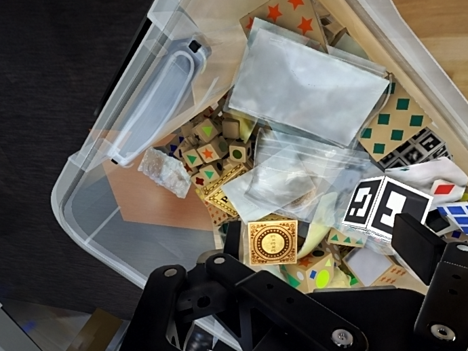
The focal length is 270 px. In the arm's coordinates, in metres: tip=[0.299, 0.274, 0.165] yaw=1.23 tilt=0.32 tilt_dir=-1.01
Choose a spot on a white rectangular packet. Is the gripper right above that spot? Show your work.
White rectangular packet: pixel (333, 89)
Spot straight below the gripper: (314, 146)
Offset right in the image ~ 0.011 m
Offset up in the image ~ 0.053 m
Image right, in the arm's axes = (cos(yaw), sin(yaw)) = (cos(1.23), sin(1.23)) = (0.334, 0.942)
Image up, in the arm's axes = (-sin(yaw), cos(yaw)) = (-0.942, 0.334)
Move = offset right * image right + offset up * image up = 0.011 * (0.334, 0.942) + 0.053 * (-0.942, 0.334) = (-0.046, 0.028) m
New position = tip + move = (0.299, 0.274) + (-0.046, 0.028) = (0.253, 0.302) m
Distance to move = sqrt((-0.046)**2 + 0.028**2) = 0.054 m
Lined up (within 0.02 m)? 0.054 >= 0.02, so no
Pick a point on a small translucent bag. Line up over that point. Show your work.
Small translucent bag: pixel (164, 172)
Spot straight below the gripper: (314, 146)
Offset right in the image ~ -0.156 m
Offset up in the image ~ -0.031 m
Image right, in the arm's axes = (cos(yaw), sin(yaw)) = (cos(1.23), sin(1.23)) = (0.334, 0.942)
Image up, in the arm's axes = (-sin(yaw), cos(yaw)) = (-0.942, 0.334)
Move = offset right * image right + offset up * image up = -0.156 * (0.334, 0.942) + (-0.031) * (-0.942, 0.334) = (-0.023, -0.157) m
New position = tip + move = (0.299, 0.274) + (-0.023, -0.157) = (0.276, 0.117) m
Distance to move = sqrt((-0.023)**2 + (-0.157)**2) = 0.159 m
Lined up before moving (within 0.02 m)? 0.159 >= 0.02, so no
